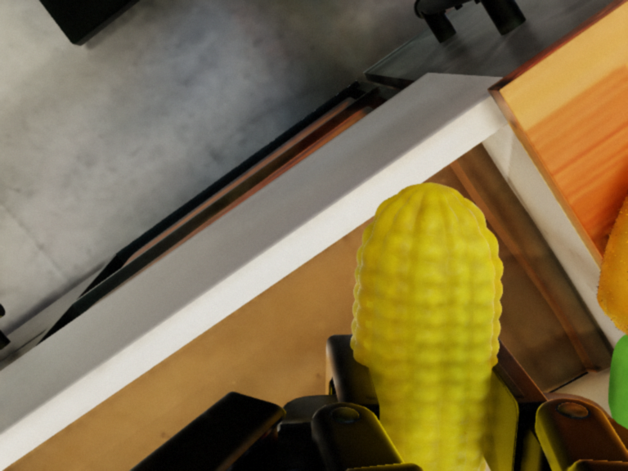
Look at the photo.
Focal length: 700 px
What distance is point <392, 265> from the camera at in mm?
=> 136
Please tell me the depth of point <196, 451> as seen from the camera. Report lengths in mm.
=> 103
Which of point <588, 405> and point <165, 150> is at the front, depth-wise?
=> point <588, 405>
Tell which is farther away: point <613, 459> or point <86, 334>.
=> point <86, 334>
What depth does the camera see point <19, 271> at in mm?
=> 801
